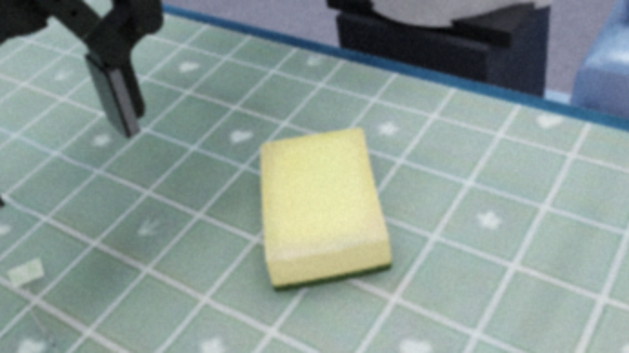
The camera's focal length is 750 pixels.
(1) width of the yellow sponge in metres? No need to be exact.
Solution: The yellow sponge: about 0.07 meters.
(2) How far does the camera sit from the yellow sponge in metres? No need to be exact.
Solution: Approximately 0.42 meters.
